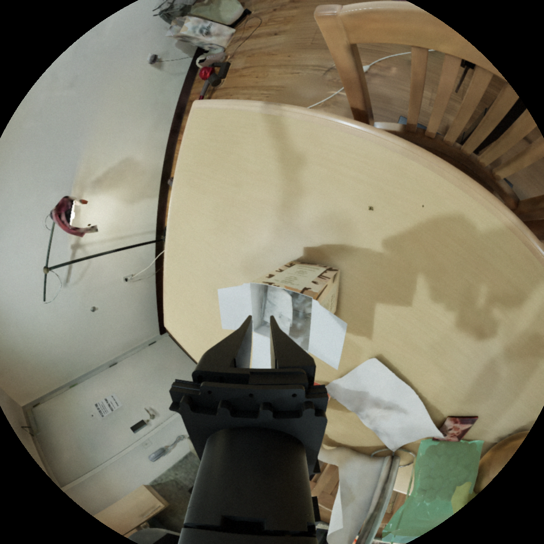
Input: Give me the depth of the white paper roll @ (358, 478). Report lengths in inches. Round it. Leave out the unit.
Output: 11
Input: I need to know if the small flat square @ (455, 421) is closer than 4 inches to the camera.
Output: no
Input: How far does the white sheet @ (365, 393) lie from the point of view of this shot? Report lengths in inches. Round it. Leave out the unit.
Output: 13
Input: which of the surface at (266, 165) and the surface at (486, 199) does the camera see from farther away
Output: surface at (266, 165)
